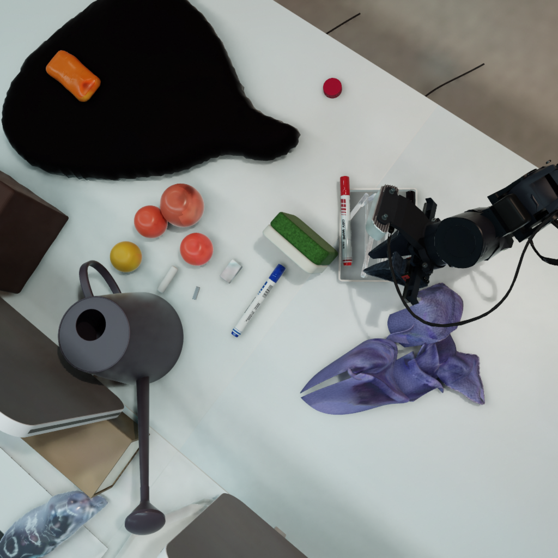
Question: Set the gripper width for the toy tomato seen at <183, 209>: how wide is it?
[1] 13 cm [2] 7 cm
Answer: [2]

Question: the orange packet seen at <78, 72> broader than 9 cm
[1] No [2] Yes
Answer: [1]

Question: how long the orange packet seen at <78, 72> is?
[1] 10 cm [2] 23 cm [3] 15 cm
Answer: [1]

